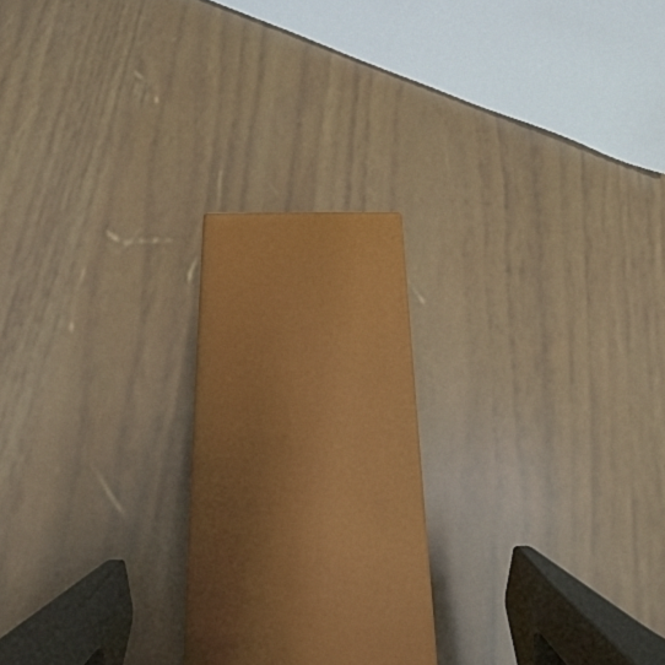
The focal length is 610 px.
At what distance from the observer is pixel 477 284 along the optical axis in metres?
0.176

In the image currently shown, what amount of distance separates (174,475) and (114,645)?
0.176 ft

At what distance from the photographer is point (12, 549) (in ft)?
0.473

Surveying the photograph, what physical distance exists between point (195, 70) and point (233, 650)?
0.586ft

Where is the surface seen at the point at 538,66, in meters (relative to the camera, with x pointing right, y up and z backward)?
(0.067, 0.086, -0.205)

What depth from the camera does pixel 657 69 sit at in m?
0.206

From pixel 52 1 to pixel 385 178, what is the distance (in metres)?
0.132

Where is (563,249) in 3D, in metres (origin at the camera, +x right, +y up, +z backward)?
(0.068, 0.024, -0.181)

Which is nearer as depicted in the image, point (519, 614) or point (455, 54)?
point (519, 614)

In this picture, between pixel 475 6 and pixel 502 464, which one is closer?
pixel 502 464

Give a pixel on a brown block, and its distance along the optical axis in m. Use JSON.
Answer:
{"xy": [287, 416], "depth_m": 0.104}

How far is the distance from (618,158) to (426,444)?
0.110 metres

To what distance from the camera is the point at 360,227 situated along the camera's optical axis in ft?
0.390

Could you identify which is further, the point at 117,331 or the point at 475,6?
the point at 475,6

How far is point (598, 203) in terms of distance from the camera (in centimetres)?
18.7

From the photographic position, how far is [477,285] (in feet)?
0.575

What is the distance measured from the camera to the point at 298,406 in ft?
0.343

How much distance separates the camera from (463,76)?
203 mm
